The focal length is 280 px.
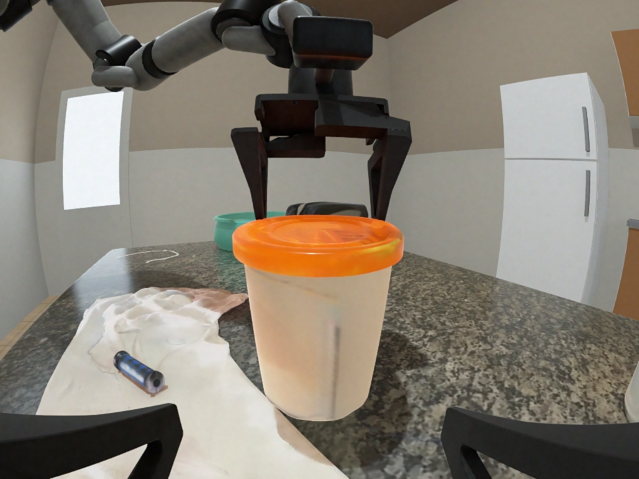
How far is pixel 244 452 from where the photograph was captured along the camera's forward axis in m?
0.142

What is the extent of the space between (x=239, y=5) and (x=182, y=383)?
0.349 metres

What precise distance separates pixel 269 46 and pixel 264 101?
0.084m

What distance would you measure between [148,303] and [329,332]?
32.4 centimetres

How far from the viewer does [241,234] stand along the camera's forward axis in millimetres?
141

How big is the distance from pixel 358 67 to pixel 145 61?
319mm

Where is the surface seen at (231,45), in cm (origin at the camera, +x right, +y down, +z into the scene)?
(-8.6, -18.9, 21.9)

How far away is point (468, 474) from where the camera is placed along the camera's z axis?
0.172 ft

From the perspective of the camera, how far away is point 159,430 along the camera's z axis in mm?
61

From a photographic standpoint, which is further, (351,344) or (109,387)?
(109,387)

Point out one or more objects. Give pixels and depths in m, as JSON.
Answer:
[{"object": "blue black cylinder", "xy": [123, 358], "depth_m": 0.195}, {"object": "orange lid", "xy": [287, 239], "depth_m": 0.146}]

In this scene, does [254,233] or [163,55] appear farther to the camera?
[163,55]

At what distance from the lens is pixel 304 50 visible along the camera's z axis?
119mm

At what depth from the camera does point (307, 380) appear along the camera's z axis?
129mm

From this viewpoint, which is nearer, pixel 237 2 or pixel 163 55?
pixel 237 2

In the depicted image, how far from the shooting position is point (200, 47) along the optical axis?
9.79 inches

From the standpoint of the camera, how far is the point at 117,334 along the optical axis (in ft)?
0.866

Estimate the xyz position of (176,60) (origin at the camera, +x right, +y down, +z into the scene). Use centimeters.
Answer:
(-17.7, -22.3, 26.9)
